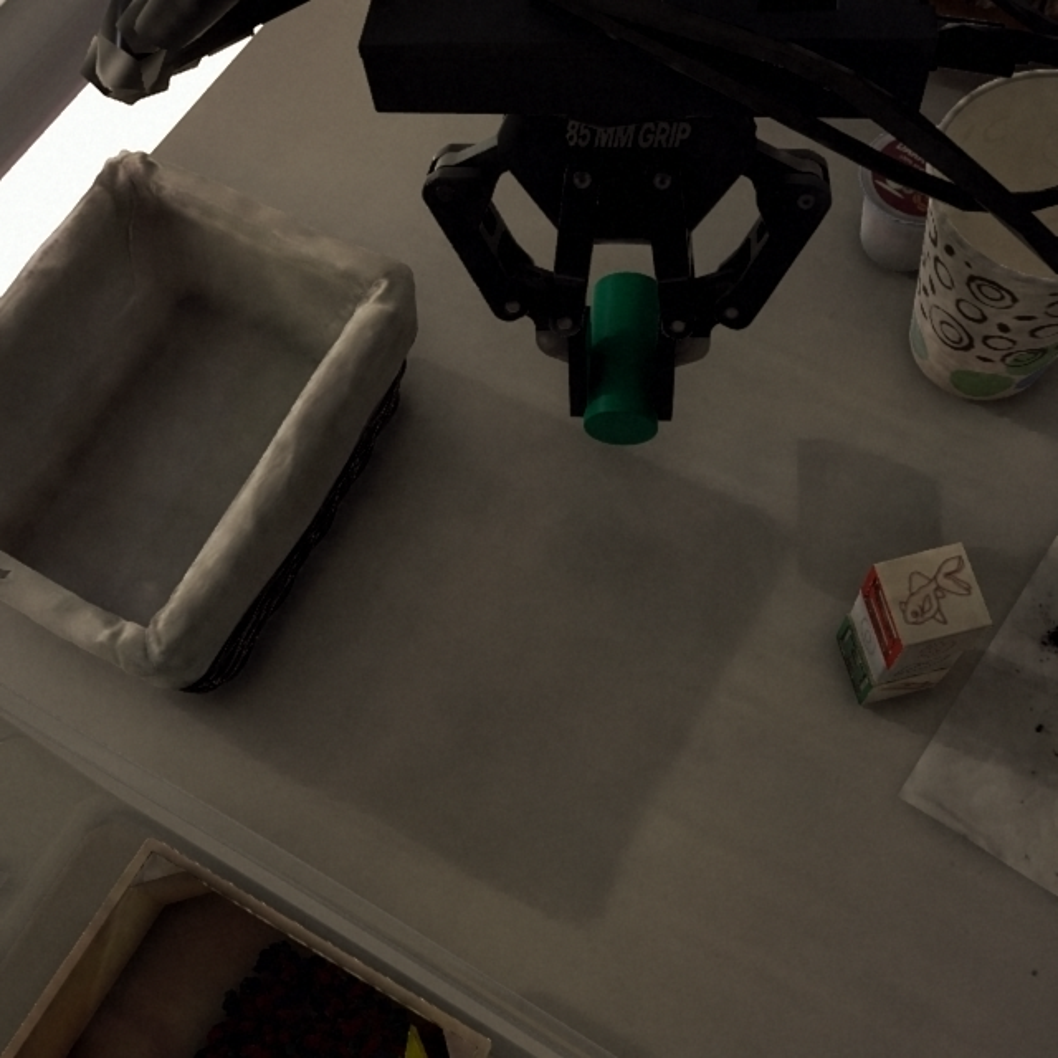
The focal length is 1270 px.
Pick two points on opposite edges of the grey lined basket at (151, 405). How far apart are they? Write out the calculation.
Real span ≈ 18.1 cm
Opposite edges: (49, 631), (275, 209)
Span in the image = √((275 − 49)² + (631 − 209)²) = 479 px
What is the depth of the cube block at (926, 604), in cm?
44.8
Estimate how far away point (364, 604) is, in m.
0.526
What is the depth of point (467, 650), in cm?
51.4
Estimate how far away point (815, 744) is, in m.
0.487
